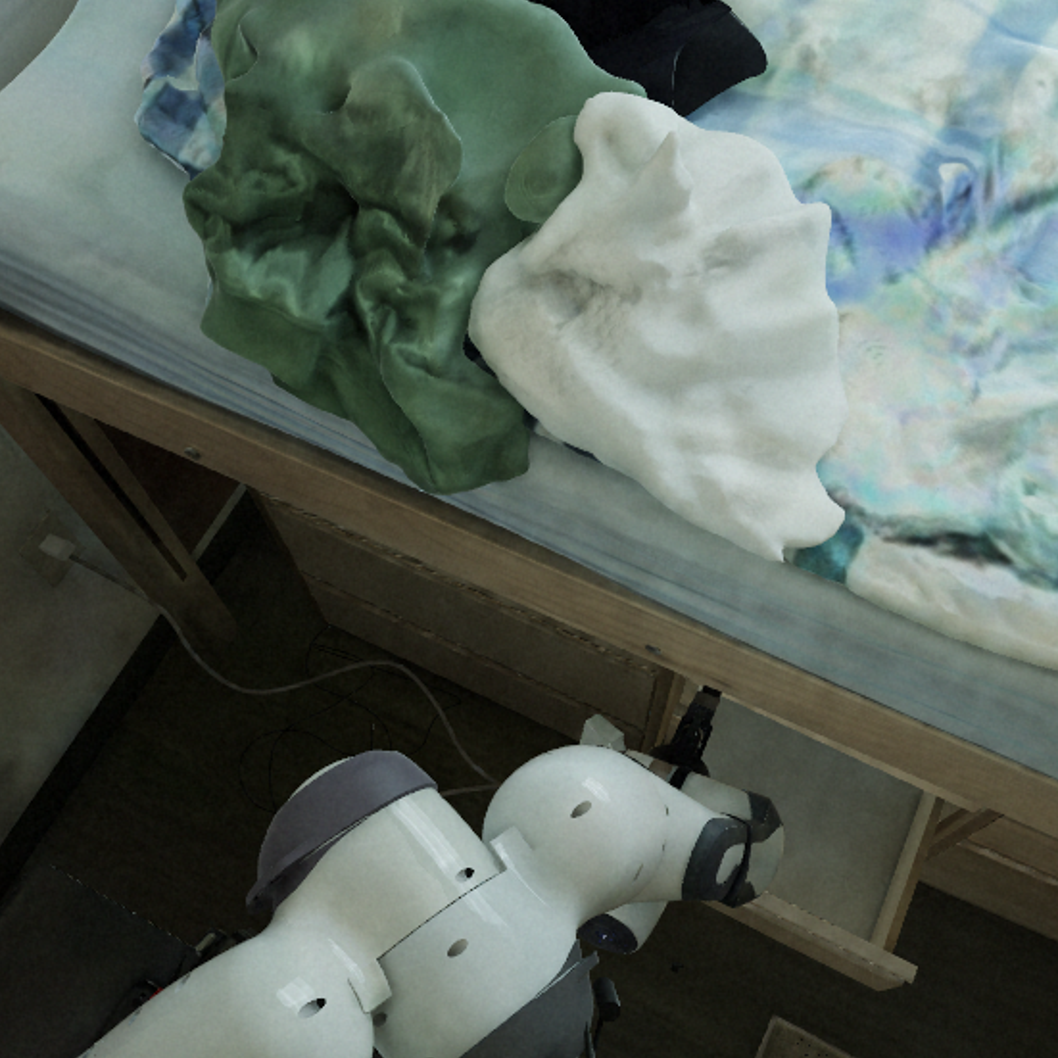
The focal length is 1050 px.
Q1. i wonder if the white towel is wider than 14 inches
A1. nope

